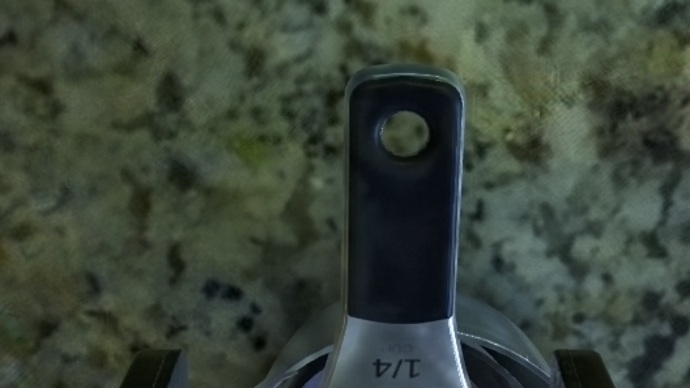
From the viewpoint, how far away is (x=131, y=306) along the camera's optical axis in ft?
0.868

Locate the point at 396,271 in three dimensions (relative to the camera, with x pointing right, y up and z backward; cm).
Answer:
(1.0, -1.5, -20.3)

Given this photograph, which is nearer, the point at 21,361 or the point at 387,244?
the point at 387,244

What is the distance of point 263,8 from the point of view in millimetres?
247

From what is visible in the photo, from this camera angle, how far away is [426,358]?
214 millimetres

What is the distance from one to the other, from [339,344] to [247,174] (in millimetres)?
61

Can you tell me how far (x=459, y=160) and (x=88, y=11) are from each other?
0.352ft

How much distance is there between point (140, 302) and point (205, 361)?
2.3cm

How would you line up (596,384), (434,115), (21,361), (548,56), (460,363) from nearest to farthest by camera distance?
1. (596,384)
2. (434,115)
3. (460,363)
4. (548,56)
5. (21,361)

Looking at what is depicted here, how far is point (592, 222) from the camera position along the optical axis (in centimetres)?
25.5

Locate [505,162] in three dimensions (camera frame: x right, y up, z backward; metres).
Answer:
(0.040, 0.008, -0.252)

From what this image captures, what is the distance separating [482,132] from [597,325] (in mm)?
58

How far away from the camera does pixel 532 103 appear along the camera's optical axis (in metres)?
0.249

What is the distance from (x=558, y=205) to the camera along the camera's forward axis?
254 millimetres

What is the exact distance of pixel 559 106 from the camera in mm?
249

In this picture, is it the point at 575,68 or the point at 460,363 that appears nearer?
the point at 460,363

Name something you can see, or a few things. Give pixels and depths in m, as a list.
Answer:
- small silver measuring cup [400, 247]: 0.201 m

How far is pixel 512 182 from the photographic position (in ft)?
0.831
